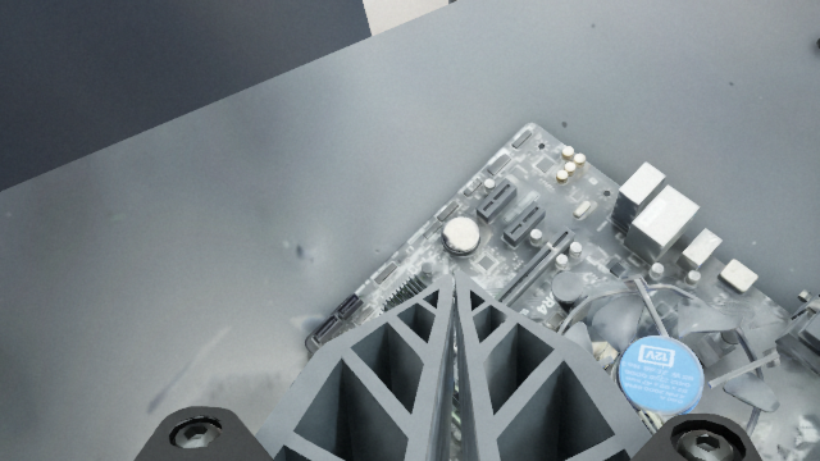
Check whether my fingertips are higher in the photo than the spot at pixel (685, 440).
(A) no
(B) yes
(B) yes
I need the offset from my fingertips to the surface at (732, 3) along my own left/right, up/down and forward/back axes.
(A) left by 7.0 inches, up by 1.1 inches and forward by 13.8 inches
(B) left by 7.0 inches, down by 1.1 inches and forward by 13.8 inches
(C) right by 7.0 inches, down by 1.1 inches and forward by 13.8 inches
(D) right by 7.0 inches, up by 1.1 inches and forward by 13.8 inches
(D) right by 7.0 inches, up by 1.1 inches and forward by 13.8 inches
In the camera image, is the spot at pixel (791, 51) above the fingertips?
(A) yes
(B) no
(A) yes
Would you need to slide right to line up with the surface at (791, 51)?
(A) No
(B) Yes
(B) Yes
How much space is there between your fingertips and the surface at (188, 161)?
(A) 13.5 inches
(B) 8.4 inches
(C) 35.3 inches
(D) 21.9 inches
(A) 13.5 inches
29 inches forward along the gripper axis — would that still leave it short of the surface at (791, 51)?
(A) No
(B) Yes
(A) No
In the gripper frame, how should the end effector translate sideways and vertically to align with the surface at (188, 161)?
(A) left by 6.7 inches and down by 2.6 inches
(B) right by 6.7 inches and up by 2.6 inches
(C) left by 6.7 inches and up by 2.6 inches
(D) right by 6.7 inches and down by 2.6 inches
(A) left by 6.7 inches and down by 2.6 inches
